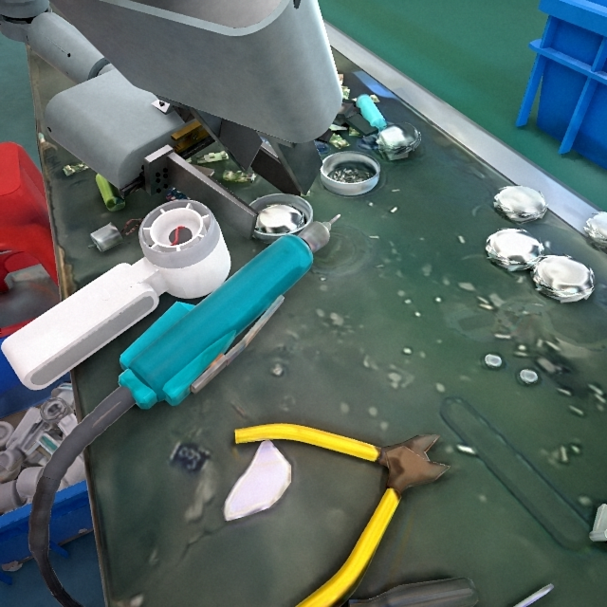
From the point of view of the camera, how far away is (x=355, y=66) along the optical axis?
64.6 centimetres

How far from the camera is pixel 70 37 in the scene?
425 millimetres

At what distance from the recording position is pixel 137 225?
0.413 m

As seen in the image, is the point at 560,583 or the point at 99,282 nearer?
the point at 560,583

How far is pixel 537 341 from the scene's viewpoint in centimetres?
32.7

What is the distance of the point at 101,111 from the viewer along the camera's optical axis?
0.382 m

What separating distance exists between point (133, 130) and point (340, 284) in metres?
0.207

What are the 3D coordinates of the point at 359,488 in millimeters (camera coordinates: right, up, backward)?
(31, -103, -263)

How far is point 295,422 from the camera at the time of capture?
0.958ft

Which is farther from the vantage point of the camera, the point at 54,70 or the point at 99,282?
the point at 54,70

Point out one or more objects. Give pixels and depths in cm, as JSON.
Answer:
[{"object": "blue battery", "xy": [375, 115], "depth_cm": 51.5}, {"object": "white handheld fan", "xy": [62, 341], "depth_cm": 30.9}, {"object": "dark grey cable", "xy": [44, 495], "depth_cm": 25.5}, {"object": "teal electric screwdriver", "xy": [162, 353], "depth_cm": 29.0}, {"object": "yellow handled cutting pliers", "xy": [409, 468], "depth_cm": 26.2}]

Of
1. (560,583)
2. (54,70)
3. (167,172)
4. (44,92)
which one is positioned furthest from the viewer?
(54,70)

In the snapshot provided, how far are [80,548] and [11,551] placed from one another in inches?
4.82

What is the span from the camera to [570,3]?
1.469 ft

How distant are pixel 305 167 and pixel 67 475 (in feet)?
2.836

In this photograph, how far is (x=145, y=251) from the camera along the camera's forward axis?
1.083ft

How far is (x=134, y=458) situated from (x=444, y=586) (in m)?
0.181

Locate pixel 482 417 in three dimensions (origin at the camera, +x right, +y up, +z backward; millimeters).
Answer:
(110, -70, -290)
